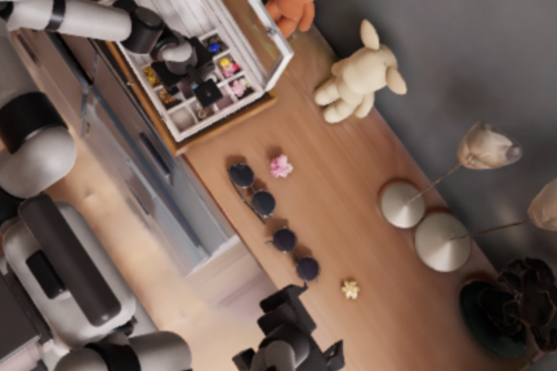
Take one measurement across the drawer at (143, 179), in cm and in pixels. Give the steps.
Actual size ≈ 47.7 cm
Edges: (87, 97), (200, 263)
Size in the image = sqrt((200 - 87)^2 + (263 - 97)^2) = 201 px
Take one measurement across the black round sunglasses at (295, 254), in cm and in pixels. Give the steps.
Actual size ≈ 11.6 cm
Edges: (275, 233), (316, 276)
Size in the image = sqrt((316 - 275)^2 + (276 - 233)^2) = 59 px
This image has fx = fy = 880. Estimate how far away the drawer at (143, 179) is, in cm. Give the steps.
Depth = focal length * actual size / size in the image = 880 * 47.7 / 201 = 208.8 cm
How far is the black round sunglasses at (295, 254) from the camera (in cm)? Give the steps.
Depth = focal length * actual size / size in the image = 880 * 11.6 / 59 = 173.0 cm
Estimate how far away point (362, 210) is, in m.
1.781
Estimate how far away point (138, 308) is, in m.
2.178
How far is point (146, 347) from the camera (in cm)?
123.8
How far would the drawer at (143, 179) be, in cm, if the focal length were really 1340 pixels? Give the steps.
Depth = focal length * actual size / size in the image = 1340 * 47.7 / 201 = 318.0 cm
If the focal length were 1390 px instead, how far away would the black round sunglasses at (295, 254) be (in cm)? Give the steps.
Depth = focal length * actual size / size in the image = 1390 * 11.6 / 59 = 273.3 cm
